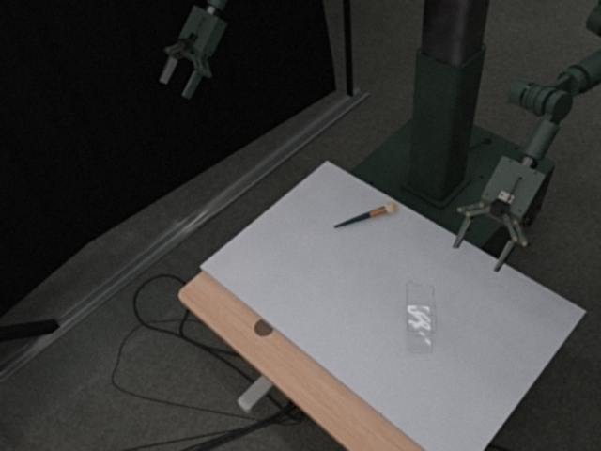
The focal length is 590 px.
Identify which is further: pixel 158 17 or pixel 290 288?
pixel 158 17

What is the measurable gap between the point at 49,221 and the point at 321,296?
1.286 meters

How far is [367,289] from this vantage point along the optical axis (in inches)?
57.01

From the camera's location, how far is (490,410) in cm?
123.2

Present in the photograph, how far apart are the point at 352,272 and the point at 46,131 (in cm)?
122.7

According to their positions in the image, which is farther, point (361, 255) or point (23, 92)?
point (23, 92)

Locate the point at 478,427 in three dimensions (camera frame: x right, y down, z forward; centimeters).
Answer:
(36.6, 41.6, 121.2)

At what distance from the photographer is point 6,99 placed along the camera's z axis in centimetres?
188.7

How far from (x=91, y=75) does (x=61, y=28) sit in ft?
0.662

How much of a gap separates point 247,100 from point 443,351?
5.280 feet

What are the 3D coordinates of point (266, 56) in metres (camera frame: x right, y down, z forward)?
(-0.147, -0.721, 2.521)

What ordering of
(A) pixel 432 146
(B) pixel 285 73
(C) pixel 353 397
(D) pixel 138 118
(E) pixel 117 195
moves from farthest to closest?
1. (B) pixel 285 73
2. (E) pixel 117 195
3. (D) pixel 138 118
4. (A) pixel 432 146
5. (C) pixel 353 397

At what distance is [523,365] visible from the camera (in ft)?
4.225

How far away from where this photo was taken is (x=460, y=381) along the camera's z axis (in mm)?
1277

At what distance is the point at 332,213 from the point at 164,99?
1.027 meters

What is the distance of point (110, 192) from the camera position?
7.776 feet

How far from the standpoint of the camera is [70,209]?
90.55 inches

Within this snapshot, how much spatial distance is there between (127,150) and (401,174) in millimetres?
1075

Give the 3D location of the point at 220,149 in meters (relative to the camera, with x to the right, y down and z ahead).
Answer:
(-0.360, -0.339, 2.645)

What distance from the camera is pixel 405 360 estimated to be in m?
1.321

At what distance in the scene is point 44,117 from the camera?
1986 mm

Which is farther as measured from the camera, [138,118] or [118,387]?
[138,118]

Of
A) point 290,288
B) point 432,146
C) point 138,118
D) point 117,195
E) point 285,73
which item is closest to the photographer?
point 290,288
